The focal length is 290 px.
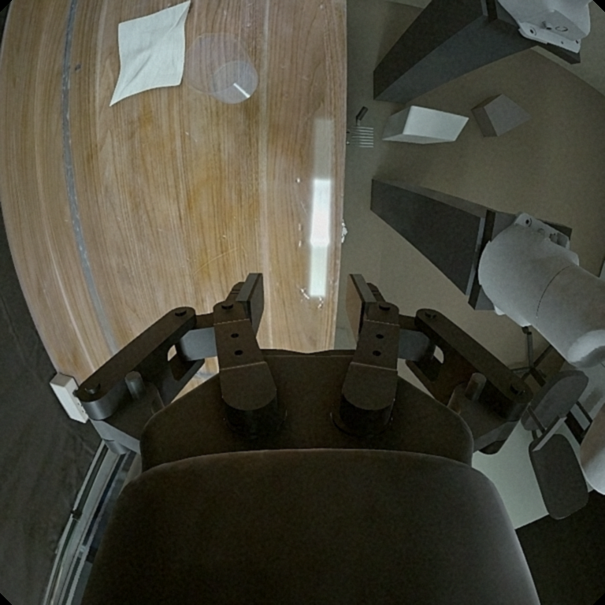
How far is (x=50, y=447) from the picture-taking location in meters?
0.500

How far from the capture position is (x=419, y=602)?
0.013m

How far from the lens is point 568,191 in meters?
1.081

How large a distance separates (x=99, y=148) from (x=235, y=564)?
533 mm

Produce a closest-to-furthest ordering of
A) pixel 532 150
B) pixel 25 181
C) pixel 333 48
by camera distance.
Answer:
pixel 333 48, pixel 25 181, pixel 532 150

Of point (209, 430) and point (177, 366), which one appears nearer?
point (209, 430)

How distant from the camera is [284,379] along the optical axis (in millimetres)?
76

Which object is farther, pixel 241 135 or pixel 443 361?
pixel 241 135

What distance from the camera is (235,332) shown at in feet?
0.282

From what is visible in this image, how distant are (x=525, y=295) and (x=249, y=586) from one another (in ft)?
1.390

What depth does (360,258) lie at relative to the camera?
1.336m

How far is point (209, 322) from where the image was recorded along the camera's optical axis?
111mm

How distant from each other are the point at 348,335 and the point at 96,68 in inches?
59.08

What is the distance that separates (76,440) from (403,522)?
984 millimetres

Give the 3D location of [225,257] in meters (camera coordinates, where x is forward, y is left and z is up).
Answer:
(0.431, 0.118, 0.070)

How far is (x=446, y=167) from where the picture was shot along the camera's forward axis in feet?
3.651

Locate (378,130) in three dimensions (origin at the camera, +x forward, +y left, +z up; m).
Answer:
(1.058, -0.326, 0.737)
